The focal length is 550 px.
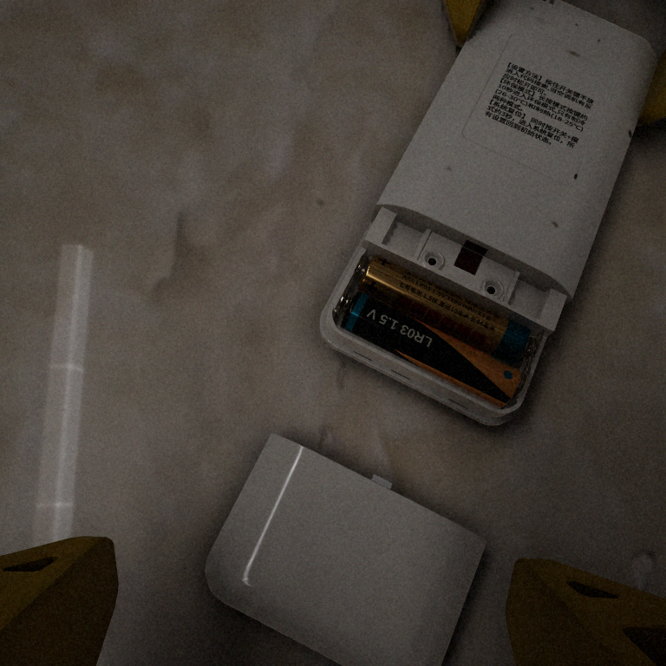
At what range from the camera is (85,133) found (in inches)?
6.08

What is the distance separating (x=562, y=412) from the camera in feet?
0.463

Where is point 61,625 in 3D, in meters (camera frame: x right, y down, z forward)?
(-0.036, 0.039, 0.072)

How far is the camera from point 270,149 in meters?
0.158

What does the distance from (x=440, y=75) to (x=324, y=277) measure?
0.078 m

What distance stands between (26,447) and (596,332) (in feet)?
0.483

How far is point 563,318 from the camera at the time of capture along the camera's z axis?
0.149 meters

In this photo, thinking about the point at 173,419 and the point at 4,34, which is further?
the point at 4,34

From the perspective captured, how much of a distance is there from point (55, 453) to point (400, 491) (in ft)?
0.268

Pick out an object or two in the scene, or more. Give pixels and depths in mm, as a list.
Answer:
- battery (471, 374): 125 mm
- white remote control (508, 214): 134 mm

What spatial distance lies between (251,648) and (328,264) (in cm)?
9.4

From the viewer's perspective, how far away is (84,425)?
130mm

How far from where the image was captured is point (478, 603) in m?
0.126

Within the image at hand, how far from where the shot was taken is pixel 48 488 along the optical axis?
0.125 metres

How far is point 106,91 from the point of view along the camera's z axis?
159 mm

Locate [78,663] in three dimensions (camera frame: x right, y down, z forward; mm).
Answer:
(-36, 47, 78)

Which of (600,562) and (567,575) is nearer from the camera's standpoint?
(567,575)

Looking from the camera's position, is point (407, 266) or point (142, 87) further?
point (142, 87)
